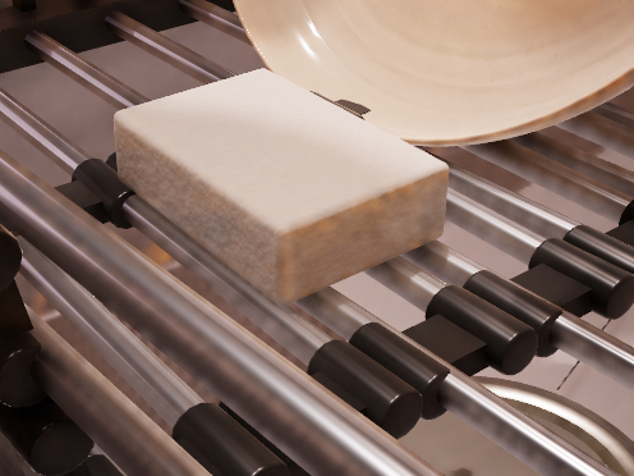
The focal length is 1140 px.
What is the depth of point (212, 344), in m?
0.11
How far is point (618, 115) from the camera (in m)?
0.31
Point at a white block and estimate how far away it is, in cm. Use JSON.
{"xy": [306, 188], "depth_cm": 23.2}
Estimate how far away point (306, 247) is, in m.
0.22
